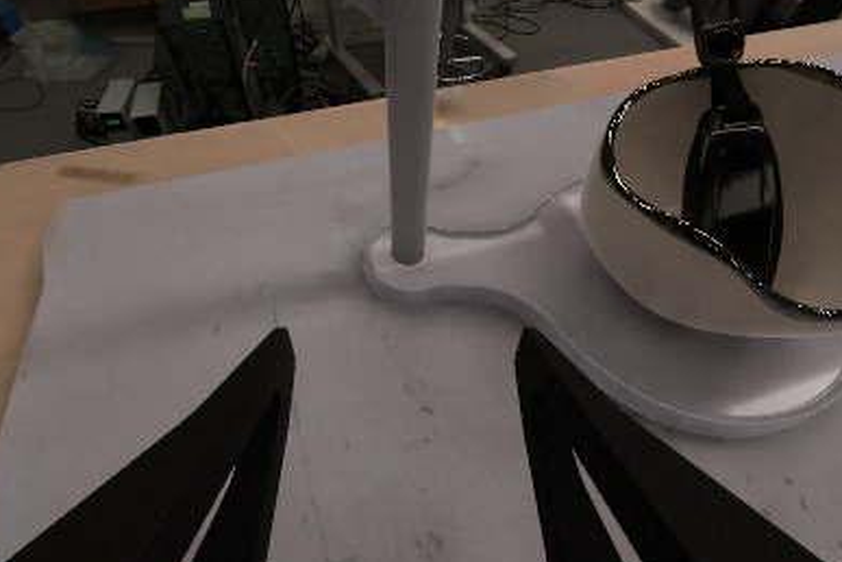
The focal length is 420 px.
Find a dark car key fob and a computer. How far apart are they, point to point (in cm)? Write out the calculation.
Dark car key fob: at (736, 177), depth ≈ 18.9 cm
Computer: at (209, 90), depth ≈ 123.6 cm
Gap in the image plane ≈ 87.8 cm
Depth gap = 123.6 - 18.9 = 104.7 cm
Total distance = sqrt(gap in the image plane^2 + depth gap^2) = sqrt(87.8^2 + 104.7^2) = 136.6 cm
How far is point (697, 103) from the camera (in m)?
0.217
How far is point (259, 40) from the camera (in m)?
1.298
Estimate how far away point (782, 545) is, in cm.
4.9
